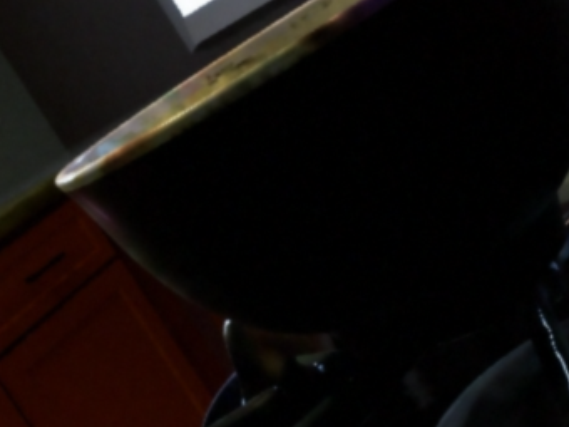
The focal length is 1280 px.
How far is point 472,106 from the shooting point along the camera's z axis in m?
0.212

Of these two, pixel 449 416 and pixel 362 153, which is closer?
pixel 362 153

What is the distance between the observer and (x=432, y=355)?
0.411 metres

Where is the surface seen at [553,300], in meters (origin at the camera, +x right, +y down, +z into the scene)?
(0.054, 0.017, 0.255)

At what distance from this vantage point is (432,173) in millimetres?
213

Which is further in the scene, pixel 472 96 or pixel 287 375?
pixel 287 375

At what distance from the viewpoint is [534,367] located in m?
0.276

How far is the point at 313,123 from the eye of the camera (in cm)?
20.6

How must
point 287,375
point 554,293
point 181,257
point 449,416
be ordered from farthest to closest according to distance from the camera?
point 287,375 > point 449,416 > point 554,293 > point 181,257

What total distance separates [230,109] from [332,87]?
0.055ft

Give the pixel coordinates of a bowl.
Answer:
(253,183)

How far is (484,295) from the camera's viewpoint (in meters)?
0.240

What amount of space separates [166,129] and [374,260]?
0.139ft

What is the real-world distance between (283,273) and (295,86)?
0.119 feet

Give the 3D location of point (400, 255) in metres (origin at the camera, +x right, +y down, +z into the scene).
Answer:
(0.020, 0.007, 0.220)

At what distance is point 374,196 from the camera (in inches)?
8.35

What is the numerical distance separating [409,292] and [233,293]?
0.032 m

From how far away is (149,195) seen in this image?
0.221m
